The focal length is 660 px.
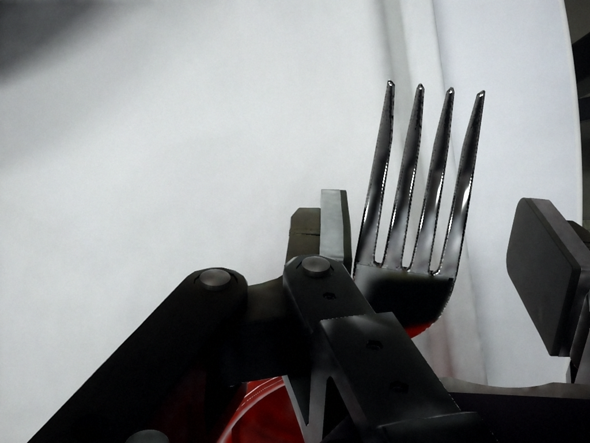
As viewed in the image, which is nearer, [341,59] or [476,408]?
[476,408]

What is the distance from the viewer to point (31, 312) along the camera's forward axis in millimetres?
267

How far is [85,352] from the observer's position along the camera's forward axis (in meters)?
0.27

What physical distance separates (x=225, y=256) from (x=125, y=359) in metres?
0.17

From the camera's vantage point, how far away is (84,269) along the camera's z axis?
0.27 m

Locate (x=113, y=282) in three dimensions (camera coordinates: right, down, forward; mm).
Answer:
(-74, 25, 267)

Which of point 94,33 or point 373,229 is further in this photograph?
point 94,33

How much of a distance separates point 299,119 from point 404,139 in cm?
4.3

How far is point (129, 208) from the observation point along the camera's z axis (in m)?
0.27

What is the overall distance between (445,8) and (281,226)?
0.11 metres

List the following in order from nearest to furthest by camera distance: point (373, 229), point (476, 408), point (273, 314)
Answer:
point (476, 408) → point (273, 314) → point (373, 229)

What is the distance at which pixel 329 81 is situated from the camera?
26.8cm

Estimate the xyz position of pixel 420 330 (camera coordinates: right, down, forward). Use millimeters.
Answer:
(32, 28, 169)

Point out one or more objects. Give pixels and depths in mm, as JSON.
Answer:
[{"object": "fork", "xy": [387, 285], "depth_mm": 158}]

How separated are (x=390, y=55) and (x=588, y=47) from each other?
301mm

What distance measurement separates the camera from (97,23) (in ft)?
0.88

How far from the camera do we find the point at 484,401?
0.309 feet

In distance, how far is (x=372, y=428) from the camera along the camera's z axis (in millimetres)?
80
